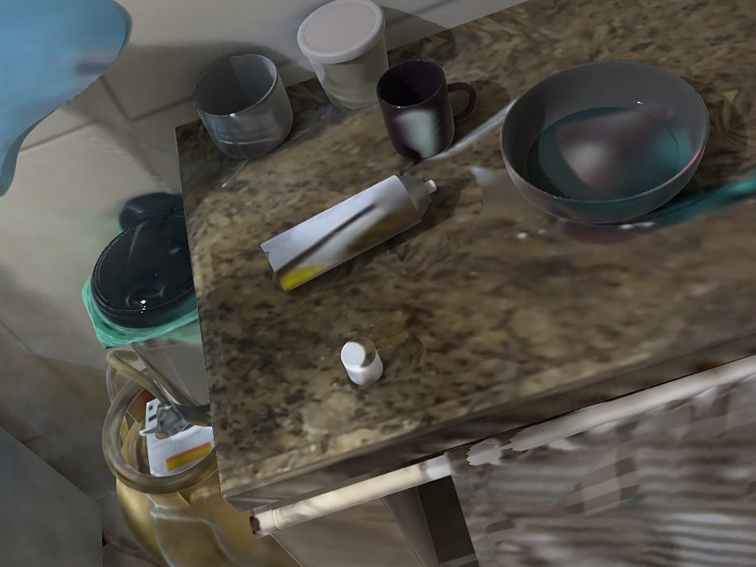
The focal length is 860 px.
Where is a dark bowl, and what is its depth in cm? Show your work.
Pixel: (647, 137)
Endpoints: (500, 141), (706, 141)
Size in the image = 706 − 500 = 206 px
Real size ≈ 20.9 cm
Distance from the camera = focal length × real size / size in the image = 860 × 20.9 / 206 = 87.3 cm
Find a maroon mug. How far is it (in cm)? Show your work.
Pixel: (429, 114)
Endpoints: (378, 79), (453, 132)
Size in the image = √((453 − 378)² + (132 − 79)²) = 92 px
Real size ≈ 10.7 cm
Distance from the camera = focal length × real size / size in the image = 860 × 10.7 / 92 = 100.0 cm
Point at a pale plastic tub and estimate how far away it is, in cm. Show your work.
Pixel: (328, 45)
Endpoints: (307, 57), (386, 51)
Size in the image = √((386 − 307)² + (57 − 51)²) = 79 px
Real size ≈ 9.9 cm
Distance from the camera = focal length × real size / size in the image = 860 × 9.9 / 79 = 107.8 cm
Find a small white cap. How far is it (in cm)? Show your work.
Pixel: (364, 364)
Endpoints: (352, 339), (371, 383)
Size in the image = √((371 − 352)² + (383 − 339)²) = 48 px
Real size ≈ 4.8 cm
Distance from the camera = focal length × real size / size in the image = 860 × 4.8 / 48 = 86.0 cm
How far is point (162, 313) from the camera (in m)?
1.14
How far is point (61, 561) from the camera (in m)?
1.56
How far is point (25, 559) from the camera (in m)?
1.45
